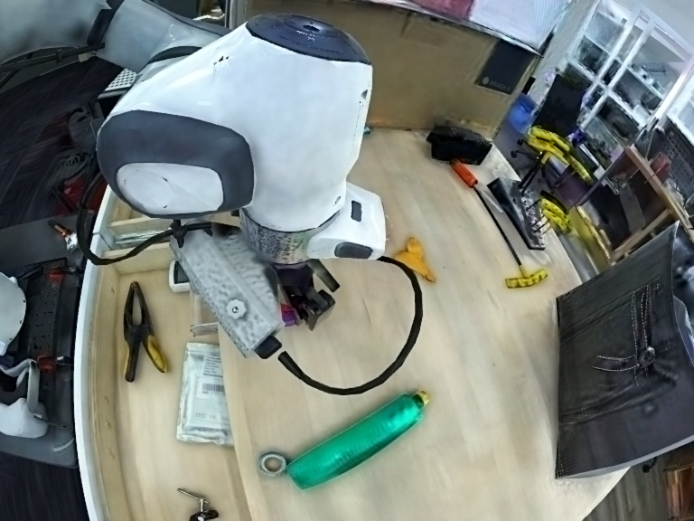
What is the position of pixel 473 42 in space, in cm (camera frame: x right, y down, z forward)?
(29.7, -51.4, 54.0)

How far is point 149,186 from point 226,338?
0.997ft

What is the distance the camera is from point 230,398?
35.7 centimetres

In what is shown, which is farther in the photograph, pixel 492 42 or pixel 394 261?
pixel 492 42

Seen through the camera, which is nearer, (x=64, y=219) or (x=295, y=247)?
(x=295, y=247)

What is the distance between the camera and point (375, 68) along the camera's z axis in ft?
1.905

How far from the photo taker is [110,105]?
2.877 ft

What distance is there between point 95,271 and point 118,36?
497mm

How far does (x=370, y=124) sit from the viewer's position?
718 millimetres

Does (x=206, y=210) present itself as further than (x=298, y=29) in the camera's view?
Yes

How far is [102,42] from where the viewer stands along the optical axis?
138 mm

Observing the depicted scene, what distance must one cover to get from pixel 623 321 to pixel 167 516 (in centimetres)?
81.6

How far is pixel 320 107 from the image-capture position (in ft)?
0.443

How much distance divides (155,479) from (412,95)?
0.995 meters

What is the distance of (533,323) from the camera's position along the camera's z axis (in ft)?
1.667

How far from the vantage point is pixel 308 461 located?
1.011 ft

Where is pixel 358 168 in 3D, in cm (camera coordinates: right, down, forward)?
(2.4, -19.9, 63.6)
